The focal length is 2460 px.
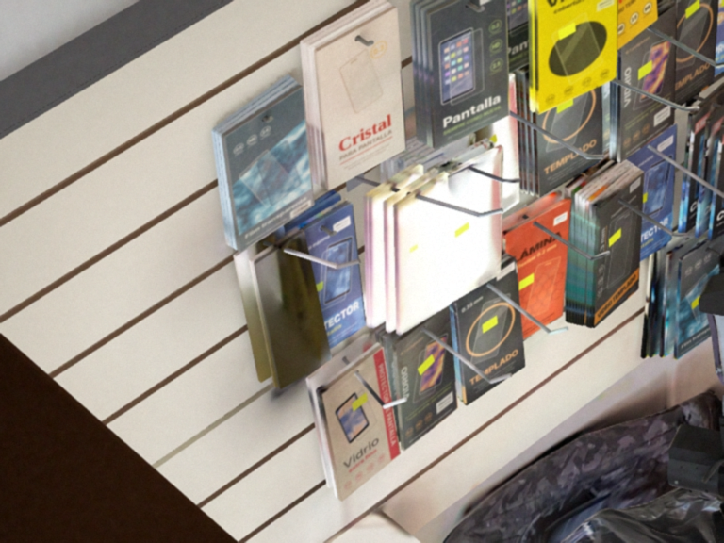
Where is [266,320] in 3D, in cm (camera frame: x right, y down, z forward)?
(-9.3, 4.7, 240.1)

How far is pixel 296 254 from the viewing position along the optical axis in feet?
7.720

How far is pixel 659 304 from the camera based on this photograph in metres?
2.974

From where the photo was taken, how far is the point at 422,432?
2706 millimetres

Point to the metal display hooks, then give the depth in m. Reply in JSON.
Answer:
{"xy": [683, 108], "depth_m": 2.461}

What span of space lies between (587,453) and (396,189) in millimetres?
848

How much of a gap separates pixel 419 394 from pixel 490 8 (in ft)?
1.659

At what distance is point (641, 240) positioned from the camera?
2.861 meters

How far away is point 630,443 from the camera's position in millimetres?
3171

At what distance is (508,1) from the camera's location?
7.933 ft

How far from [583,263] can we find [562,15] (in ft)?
1.441

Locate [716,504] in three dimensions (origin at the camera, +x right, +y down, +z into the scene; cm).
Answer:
(43.8, 28.8, 303.7)

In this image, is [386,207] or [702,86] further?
[702,86]

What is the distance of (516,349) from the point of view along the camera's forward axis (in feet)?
9.004

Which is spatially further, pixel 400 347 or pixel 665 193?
pixel 665 193

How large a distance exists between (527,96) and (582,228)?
0.221 m

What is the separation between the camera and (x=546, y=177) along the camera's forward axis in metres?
2.628

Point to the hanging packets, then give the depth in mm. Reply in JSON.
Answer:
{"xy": [585, 239], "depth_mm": 2710}

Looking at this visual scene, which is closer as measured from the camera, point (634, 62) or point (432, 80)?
point (432, 80)
